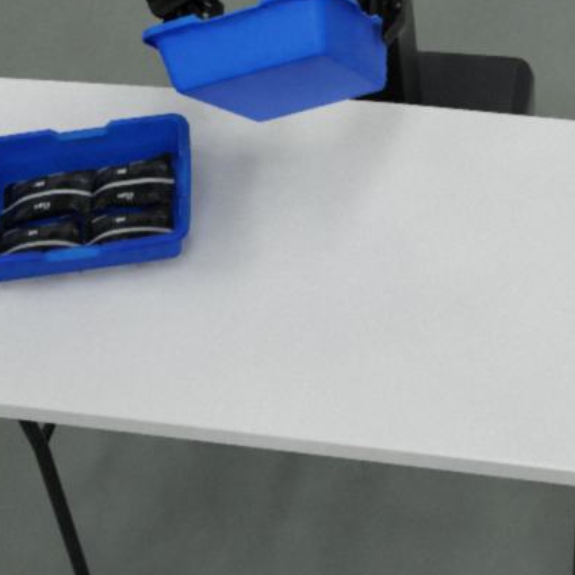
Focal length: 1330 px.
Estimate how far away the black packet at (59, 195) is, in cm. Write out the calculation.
Physical size: about 13.7 cm
Endpoints: (3, 206), (91, 190)
Size in the image = sqrt((91 - 3)^2 + (206 - 190)^2) = 89 px
Depth = focal length * physical size / size in the image = 1330 * 13.7 / 89 = 204.7 cm
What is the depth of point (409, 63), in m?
2.526
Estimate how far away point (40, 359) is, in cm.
178.3
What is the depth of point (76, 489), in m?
2.505
